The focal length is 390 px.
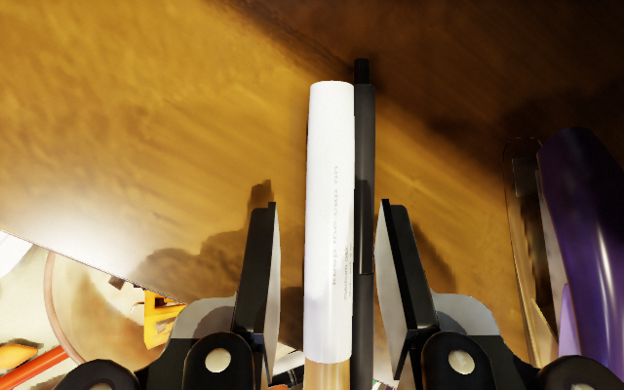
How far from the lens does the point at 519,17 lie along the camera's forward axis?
178 mm

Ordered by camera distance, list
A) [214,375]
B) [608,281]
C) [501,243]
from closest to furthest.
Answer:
[214,375] → [608,281] → [501,243]

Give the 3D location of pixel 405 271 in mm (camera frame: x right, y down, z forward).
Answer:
(20, 17, 84)

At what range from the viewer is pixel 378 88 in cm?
15.1

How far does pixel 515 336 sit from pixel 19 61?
214mm

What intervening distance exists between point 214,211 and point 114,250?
0.105ft

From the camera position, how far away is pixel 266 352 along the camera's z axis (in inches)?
3.11

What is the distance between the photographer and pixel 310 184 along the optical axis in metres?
0.131

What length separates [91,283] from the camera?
0.666ft

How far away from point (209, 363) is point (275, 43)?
0.353 ft

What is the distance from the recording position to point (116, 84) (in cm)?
11.8

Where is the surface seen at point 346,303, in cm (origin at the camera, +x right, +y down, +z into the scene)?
(1.2, 3.6, 13.0)

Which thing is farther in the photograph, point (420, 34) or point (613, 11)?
point (613, 11)

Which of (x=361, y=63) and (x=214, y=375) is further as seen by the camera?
(x=361, y=63)

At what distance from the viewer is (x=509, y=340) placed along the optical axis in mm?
177

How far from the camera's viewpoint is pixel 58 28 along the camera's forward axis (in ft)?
0.369

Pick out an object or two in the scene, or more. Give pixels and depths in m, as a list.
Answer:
- orange-red cylinder [50,357]: 0.207 m
- white marker [331,195]: 0.127 m
